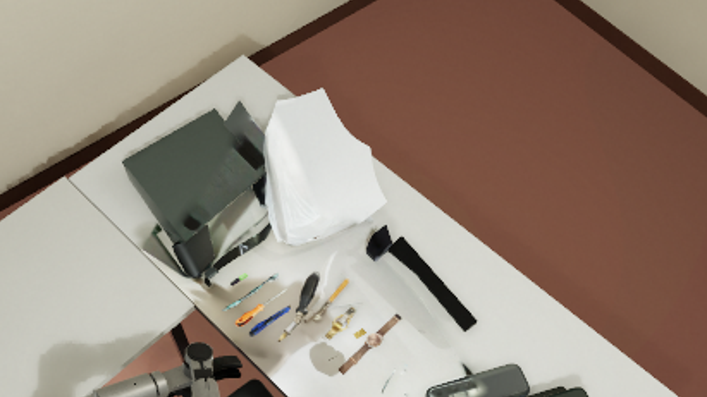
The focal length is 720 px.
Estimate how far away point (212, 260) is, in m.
2.007
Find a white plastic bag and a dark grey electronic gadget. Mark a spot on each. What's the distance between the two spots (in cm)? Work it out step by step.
White plastic bag: pixel (325, 172), depth ≈ 198.3 cm
Dark grey electronic gadget: pixel (468, 387), depth ≈ 181.5 cm
Difference in the image plane ≈ 66.8 cm
Depth difference = 198.3 − 181.5 = 16.8 cm
Straight-line distance = √(difference in the image plane² + depth difference²) = √(66.8² + 16.8²) = 68.9 cm
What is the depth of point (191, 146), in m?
2.084
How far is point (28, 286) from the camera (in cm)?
198.9
